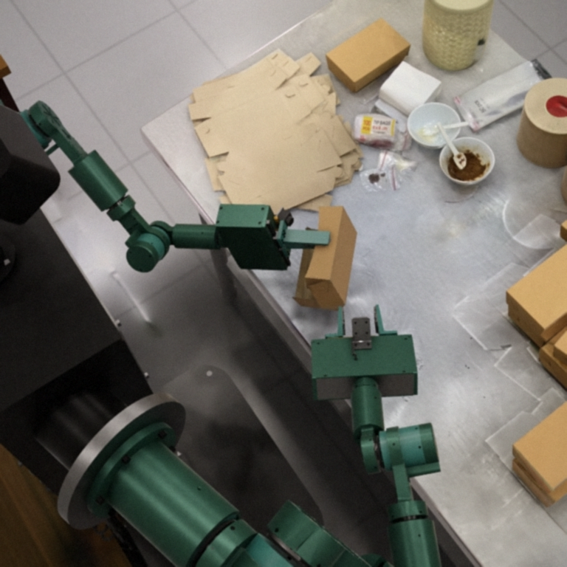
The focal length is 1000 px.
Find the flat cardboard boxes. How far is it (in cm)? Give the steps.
Pixel: (250, 133)
Opposite edges: (217, 168), (303, 126)
Apparent size = sqrt((303 - 217)^2 + (168 - 126)^2) = 96 px
Real size: about 18.8 cm
Distance from the camera = focal length * real size / apparent size = 1000 * 18.8 / 96 = 195.8 cm
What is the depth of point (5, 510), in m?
1.963
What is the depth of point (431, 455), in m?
1.282
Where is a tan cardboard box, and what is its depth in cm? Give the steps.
Pixel: (328, 294)
Opposite edges: (317, 308), (334, 206)
Apparent size = sqrt((334 - 317)^2 + (308 - 206)^2) = 103 px
Real size: about 18.2 cm
Distance from the camera = focal length * real size / apparent size = 1000 * 18.2 / 103 = 176.7 cm
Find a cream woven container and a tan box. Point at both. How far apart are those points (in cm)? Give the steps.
Cream woven container: at (444, 39), depth: about 191.3 cm
Tan box: at (350, 64), depth: about 195.6 cm
Gap in the image plane: about 18.1 cm
Depth gap = 195.6 - 191.3 = 4.3 cm
Distance = sqrt(gap in the image plane^2 + depth gap^2) = sqrt(18.1^2 + 4.3^2) = 18.6 cm
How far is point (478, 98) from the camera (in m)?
1.948
